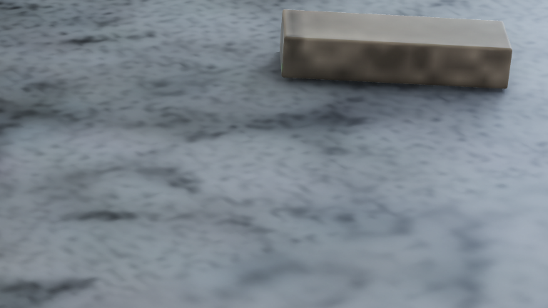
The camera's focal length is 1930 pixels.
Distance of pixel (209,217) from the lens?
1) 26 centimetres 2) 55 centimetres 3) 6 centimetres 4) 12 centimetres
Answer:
2
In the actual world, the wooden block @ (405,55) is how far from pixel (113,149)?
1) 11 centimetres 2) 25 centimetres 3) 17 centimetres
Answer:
1
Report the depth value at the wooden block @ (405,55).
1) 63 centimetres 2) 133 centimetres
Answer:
1
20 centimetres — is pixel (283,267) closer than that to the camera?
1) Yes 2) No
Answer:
2
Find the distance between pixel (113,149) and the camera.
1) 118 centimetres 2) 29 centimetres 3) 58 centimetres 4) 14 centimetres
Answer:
3
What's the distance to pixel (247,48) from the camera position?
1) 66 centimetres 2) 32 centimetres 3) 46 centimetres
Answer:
1
